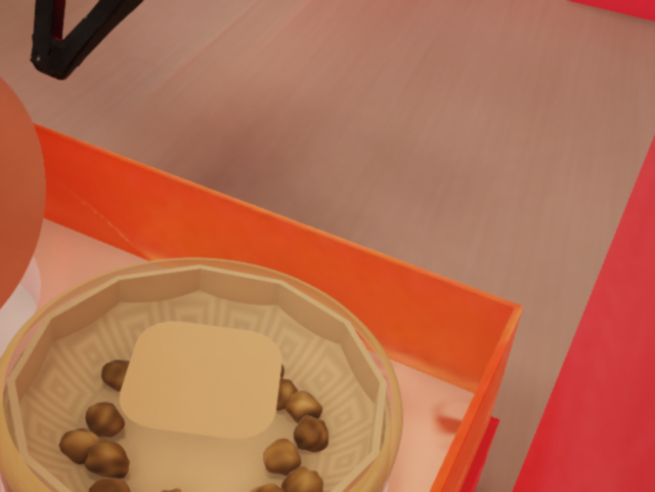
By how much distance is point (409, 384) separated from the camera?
30.1cm

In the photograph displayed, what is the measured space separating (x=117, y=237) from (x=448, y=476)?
16.7 cm

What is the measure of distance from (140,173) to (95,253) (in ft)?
0.132

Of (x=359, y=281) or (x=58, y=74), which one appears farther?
(x=58, y=74)

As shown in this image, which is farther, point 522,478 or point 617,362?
point 522,478

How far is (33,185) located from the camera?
283 mm

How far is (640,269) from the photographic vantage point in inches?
7.16

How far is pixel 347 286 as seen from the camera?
0.989 feet

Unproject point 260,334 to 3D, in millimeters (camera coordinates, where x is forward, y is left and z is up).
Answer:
(266, 20, -26)

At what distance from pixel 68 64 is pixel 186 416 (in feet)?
0.549

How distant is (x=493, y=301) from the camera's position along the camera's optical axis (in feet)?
0.919

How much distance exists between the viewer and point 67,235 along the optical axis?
0.341 meters

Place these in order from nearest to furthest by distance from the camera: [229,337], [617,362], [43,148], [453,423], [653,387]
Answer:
1. [653,387]
2. [617,362]
3. [229,337]
4. [453,423]
5. [43,148]

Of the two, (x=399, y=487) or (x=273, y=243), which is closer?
(x=399, y=487)

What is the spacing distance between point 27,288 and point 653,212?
0.801 feet

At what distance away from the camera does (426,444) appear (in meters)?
0.281

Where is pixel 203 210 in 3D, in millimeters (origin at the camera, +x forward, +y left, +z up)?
(311, 43, 12)

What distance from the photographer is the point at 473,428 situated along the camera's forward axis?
0.821 feet

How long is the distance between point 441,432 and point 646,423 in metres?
0.161

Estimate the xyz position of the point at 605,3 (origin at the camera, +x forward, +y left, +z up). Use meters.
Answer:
(0.765, -0.235, 0.205)

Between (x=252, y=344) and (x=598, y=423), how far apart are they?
0.116 m

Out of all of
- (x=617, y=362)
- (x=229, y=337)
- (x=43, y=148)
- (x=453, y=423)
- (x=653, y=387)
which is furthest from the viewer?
(x=43, y=148)

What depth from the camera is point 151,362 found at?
251mm
